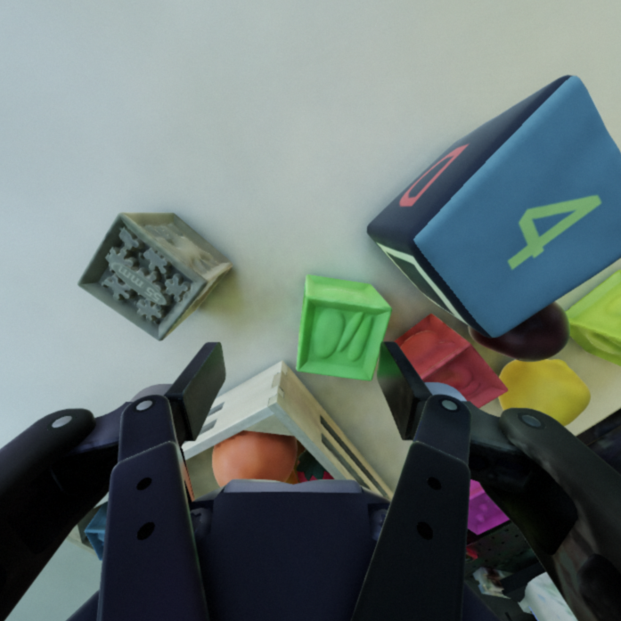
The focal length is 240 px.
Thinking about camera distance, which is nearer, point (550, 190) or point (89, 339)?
point (550, 190)

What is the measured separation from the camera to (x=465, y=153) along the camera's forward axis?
0.110 metres

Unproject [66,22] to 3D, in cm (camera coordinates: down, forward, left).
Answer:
(-16.3, 13.7, 13.9)

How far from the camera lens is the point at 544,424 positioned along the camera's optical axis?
0.206 feet

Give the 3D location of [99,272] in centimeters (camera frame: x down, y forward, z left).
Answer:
(-2.2, 13.7, 12.2)

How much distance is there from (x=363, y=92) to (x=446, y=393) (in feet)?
0.584

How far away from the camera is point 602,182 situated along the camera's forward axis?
9.5 centimetres

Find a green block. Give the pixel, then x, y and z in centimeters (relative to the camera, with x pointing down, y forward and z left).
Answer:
(338,335), at (1.7, 15.3, -1.7)

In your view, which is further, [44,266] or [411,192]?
[44,266]

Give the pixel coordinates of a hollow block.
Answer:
(158, 249)

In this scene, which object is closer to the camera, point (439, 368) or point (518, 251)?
point (518, 251)

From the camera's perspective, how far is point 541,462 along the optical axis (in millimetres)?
57

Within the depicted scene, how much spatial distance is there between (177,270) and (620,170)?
0.204 metres

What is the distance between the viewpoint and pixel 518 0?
0.138m

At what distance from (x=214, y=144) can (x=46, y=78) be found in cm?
10.2

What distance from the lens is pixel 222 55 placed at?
0.144m

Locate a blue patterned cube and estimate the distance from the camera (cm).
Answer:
[513,206], 9.8 cm

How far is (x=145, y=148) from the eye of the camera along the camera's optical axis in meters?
0.160

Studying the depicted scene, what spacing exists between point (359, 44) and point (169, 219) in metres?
0.158

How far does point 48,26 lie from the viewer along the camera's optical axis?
138 mm
